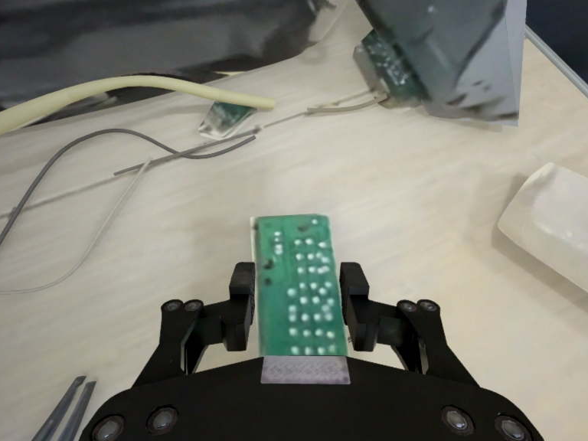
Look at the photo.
Tell me the distance between the camera and pixel (125, 59). Measure in cm. 15.3 cm.
What distance separates the pale wire at (107, 219) from the camera, in cm? It's about 15.9 cm away.
Estimate the distance between the camera and the pale yellow cable at (18, 113). Measure in cm. Close to 13.2 cm.
What's the distance from my viewpoint to pixel (261, 340), in cm? 11.7 cm or so.
